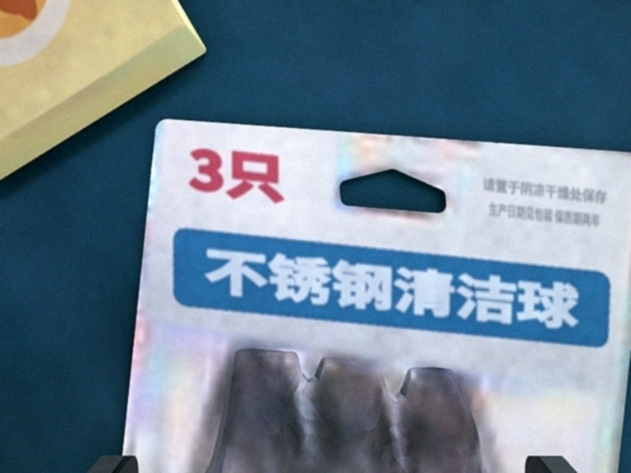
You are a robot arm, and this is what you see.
pixel (399,11) depth from viewpoint	16 cm.
depth reading for pixel (223,0)	16 cm.
range to pixel (68,309)	17 cm.
pixel (446,21) camera distance	16 cm.
Euclidean distance pixel (362,98) to pixel (68,309)	10 cm.
depth at pixel (81,263)	17 cm.
pixel (208,20) / pixel (446,21) distance	6 cm.
